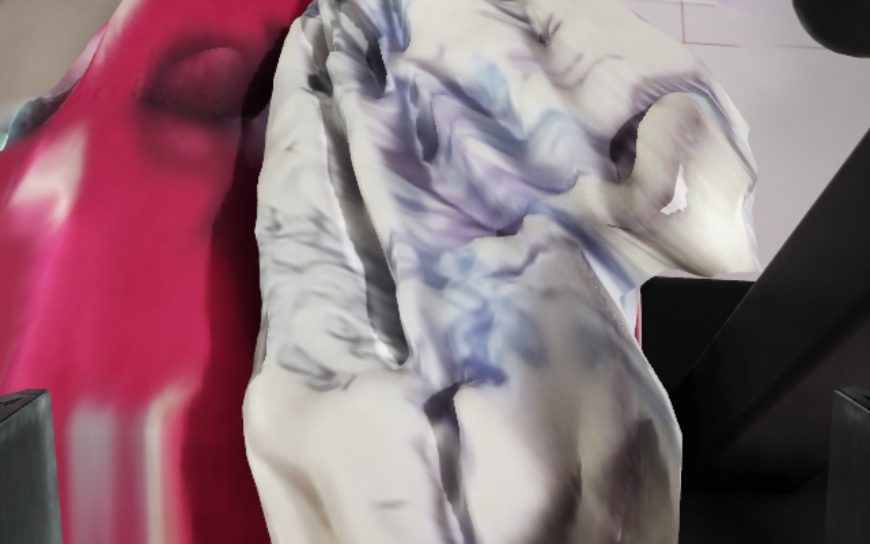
Compute the x-y correction (gripper frame, no approach) needed to point the gripper at the spot at pixel [653, 170]. No need to be exact.
right: 0.03 m / up: 0.04 m
Where does the spot at pixel [84, 97] sit relative to the end effector, in its frame, along all three axes? No need to be exact.
left: 0.08 m / up: 0.05 m / forward: 0.08 m
how far to strafe and how far to raise or lower to aim at the spot at pixel [742, 140]
No need to be exact.
right: 0.06 m / up: 0.04 m
